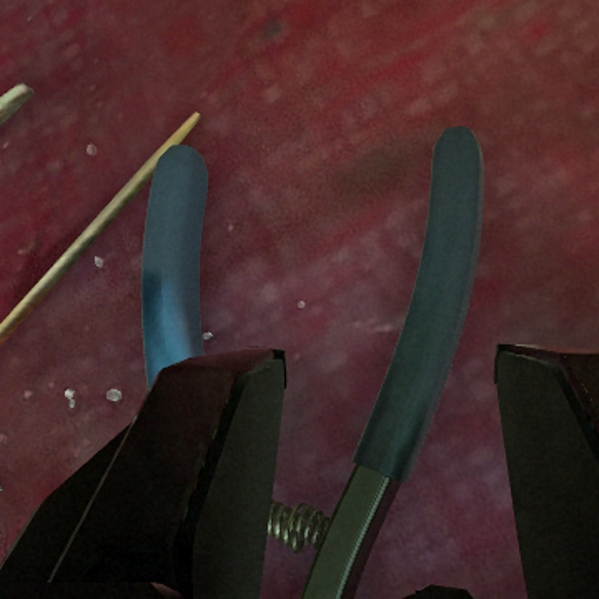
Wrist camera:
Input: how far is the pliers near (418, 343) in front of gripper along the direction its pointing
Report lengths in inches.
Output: 2
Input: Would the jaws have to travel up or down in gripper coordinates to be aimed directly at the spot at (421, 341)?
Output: down
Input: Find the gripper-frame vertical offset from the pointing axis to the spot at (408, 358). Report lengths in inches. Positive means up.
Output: -1
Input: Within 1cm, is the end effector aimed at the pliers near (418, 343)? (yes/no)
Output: No.
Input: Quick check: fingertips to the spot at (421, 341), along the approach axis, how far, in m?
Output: 0.06
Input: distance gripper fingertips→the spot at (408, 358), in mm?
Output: 65
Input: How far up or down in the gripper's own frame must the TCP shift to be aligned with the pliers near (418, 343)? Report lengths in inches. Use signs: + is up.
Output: -1
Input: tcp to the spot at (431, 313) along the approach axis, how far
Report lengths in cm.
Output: 6
